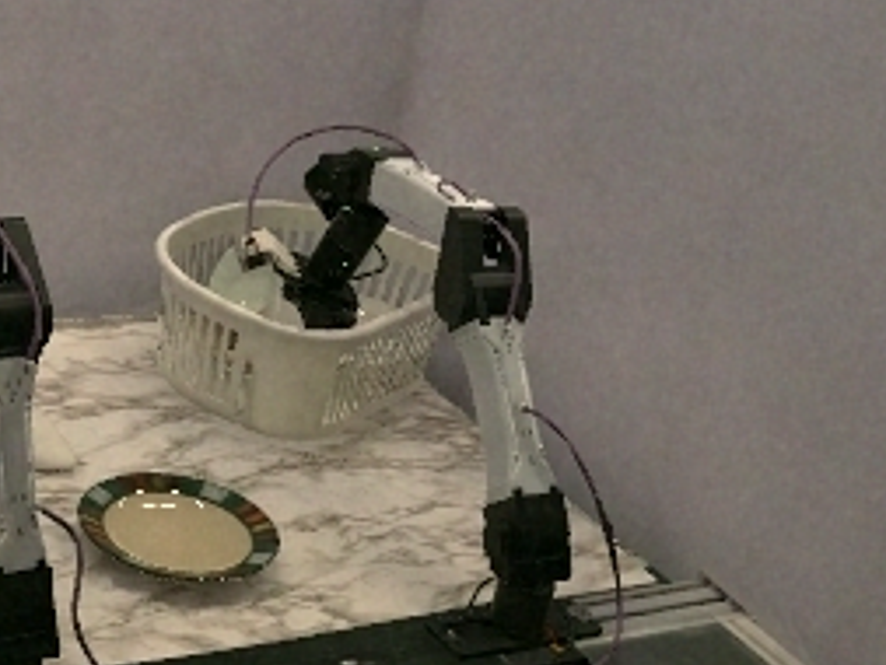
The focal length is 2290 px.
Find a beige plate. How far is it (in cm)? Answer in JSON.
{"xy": [155, 533], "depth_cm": 247.3}
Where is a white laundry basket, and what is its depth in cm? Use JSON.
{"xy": [278, 400], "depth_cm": 272.7}
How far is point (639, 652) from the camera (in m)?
2.472
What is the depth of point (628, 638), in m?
2.494
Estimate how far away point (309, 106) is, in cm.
303.2
